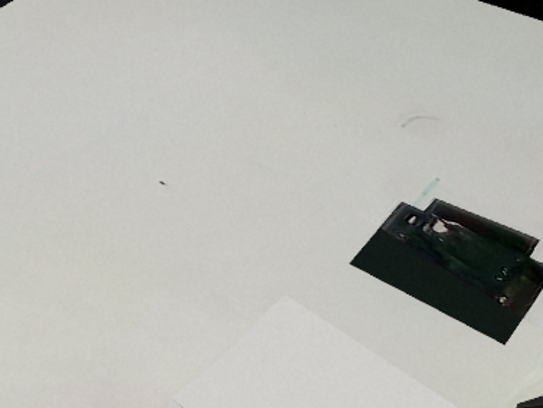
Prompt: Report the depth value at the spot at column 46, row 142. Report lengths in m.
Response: 1.241

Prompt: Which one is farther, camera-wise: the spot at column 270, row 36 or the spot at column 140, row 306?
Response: spot at column 270, row 36

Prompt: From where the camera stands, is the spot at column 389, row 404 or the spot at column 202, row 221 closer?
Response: spot at column 389, row 404

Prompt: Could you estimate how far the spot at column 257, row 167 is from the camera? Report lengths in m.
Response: 1.226

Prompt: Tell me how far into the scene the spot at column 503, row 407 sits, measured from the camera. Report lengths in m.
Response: 1.008

